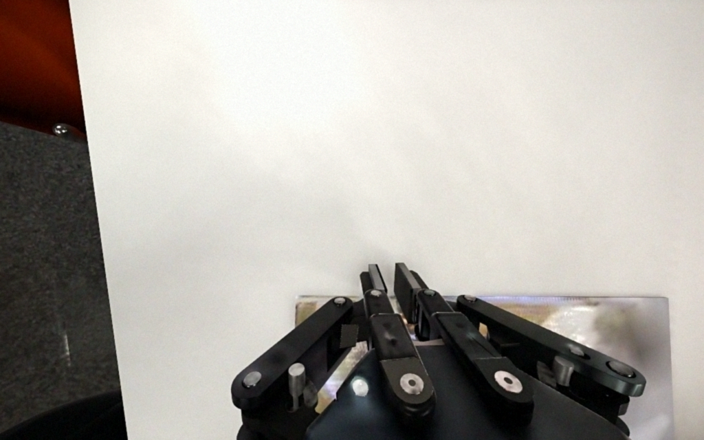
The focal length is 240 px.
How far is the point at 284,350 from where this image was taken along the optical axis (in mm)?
84

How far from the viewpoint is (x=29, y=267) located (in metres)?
0.815

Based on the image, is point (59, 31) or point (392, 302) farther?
point (59, 31)

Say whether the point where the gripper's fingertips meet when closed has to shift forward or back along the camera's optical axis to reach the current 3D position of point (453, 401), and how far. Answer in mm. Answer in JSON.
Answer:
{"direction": "back", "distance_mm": 100}

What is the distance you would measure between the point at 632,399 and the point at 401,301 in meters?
0.203

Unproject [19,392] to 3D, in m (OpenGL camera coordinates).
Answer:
(-1.114, -0.577, -0.791)

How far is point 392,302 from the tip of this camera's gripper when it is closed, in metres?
0.019

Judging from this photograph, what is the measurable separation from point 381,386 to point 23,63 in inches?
15.78

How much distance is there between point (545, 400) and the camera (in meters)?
0.067

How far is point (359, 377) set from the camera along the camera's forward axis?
73mm

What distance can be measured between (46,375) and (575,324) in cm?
142.7

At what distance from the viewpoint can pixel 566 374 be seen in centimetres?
7.9

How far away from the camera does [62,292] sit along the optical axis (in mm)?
818

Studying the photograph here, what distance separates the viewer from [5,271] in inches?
31.83

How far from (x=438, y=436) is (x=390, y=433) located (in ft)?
0.037

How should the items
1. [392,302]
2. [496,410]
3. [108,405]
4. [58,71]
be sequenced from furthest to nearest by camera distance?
[108,405], [58,71], [392,302], [496,410]

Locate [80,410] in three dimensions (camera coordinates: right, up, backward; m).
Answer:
(-0.336, -0.236, -0.292)

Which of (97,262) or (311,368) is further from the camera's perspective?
(97,262)

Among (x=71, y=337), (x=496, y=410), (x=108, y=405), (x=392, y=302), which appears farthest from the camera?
(x=71, y=337)

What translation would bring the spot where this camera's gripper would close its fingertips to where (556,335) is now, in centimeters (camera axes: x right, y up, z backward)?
(5.5, -0.4, 7.5)

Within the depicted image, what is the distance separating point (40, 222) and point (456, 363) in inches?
53.06

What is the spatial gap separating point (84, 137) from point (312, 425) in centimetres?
35.9

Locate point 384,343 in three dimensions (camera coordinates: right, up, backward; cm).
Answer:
(1.1, -4.1, -7.9)

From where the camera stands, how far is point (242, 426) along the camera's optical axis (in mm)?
77

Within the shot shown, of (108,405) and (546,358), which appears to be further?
(108,405)

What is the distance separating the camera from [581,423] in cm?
6.1

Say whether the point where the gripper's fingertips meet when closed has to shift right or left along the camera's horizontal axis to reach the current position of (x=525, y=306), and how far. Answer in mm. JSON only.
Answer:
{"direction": "right", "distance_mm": 106}
